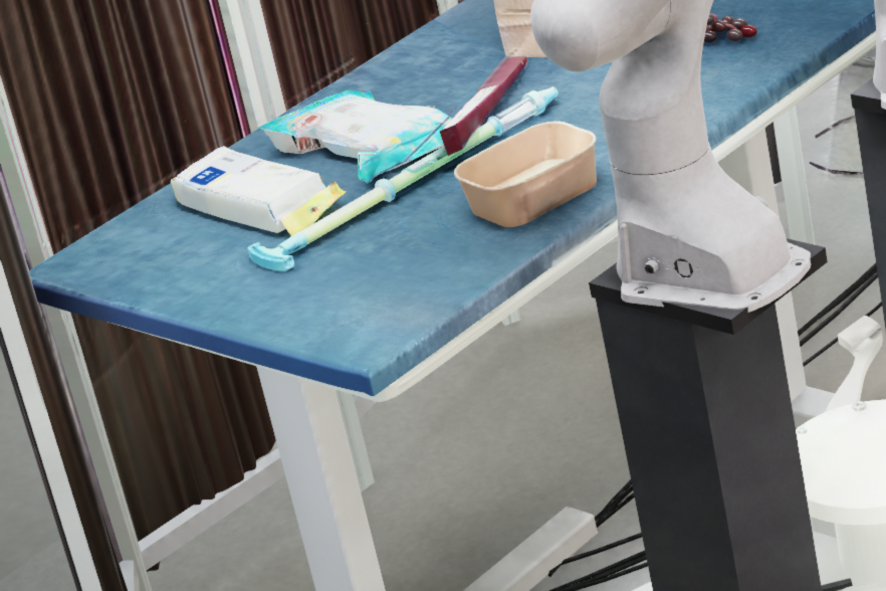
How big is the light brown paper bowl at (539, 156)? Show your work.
True size ≈ 16.8 cm
Edge pixels: (469, 204), (595, 141)
Apparent size = sqrt((595 - 469)^2 + (204 - 141)^2) = 141 px
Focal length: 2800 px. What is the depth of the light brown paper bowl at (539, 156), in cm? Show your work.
Distance = focal length * true size / apparent size = 2800 * 16.8 / 141 = 333.6 cm
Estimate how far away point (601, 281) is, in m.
3.115
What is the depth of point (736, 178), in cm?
401.0
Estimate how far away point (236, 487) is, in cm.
406.1
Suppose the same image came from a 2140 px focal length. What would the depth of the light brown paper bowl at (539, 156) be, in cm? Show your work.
Distance = focal length * true size / apparent size = 2140 * 16.8 / 141 = 255.0 cm
